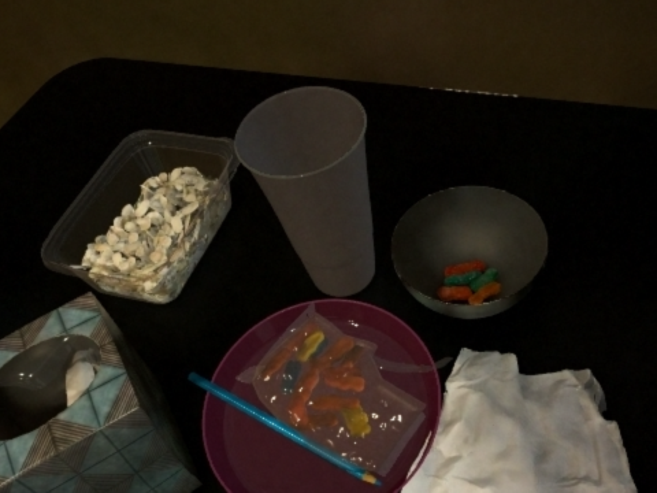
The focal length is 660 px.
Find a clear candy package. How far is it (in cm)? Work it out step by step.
Position in the image: (301, 389)
Opposite edges: (266, 353), (420, 424)
Apparent size = sqrt((420 - 266)**2 + (424 - 353)**2) = 170 px
Real size ~ 13.8 cm
Distance = focal length * real size / apparent size = 660 * 13.8 / 170 = 53.6 cm
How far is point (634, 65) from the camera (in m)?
0.634
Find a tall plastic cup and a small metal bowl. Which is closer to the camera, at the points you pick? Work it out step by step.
Tall plastic cup: pixel (304, 195), depth ~ 46.9 cm
Small metal bowl: pixel (456, 212), depth ~ 58.2 cm
Depths: 46.9 < 58.2
Closer: tall plastic cup
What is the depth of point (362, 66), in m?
0.777
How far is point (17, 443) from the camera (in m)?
0.410
